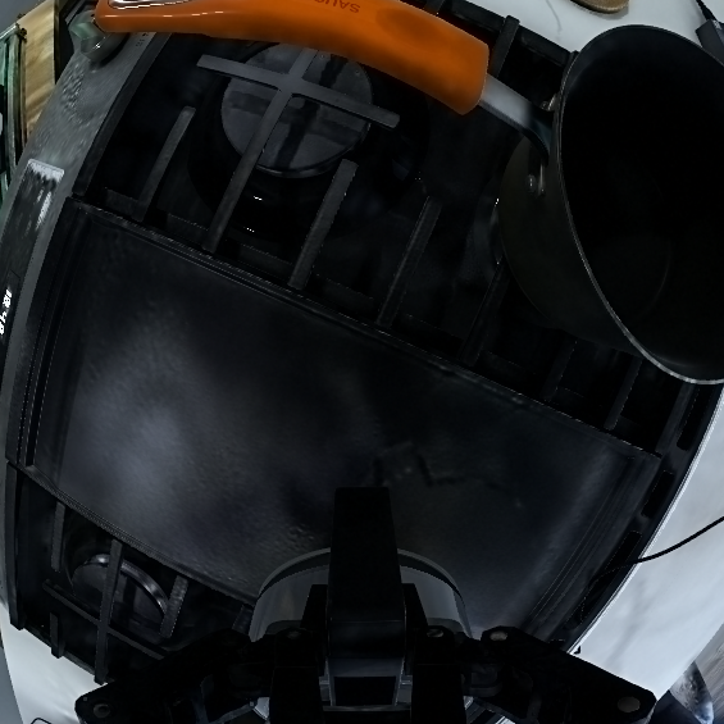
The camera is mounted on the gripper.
### Report the depth value at the stove grate at (101,150). Roughly is fine.
0.23 m

### What distance is the black pot at (613,240) from the camera at? Roughly is fine.
0.23 m

### What's the camera depth reading for the point at (256,49)? Roughly is fine.
0.26 m

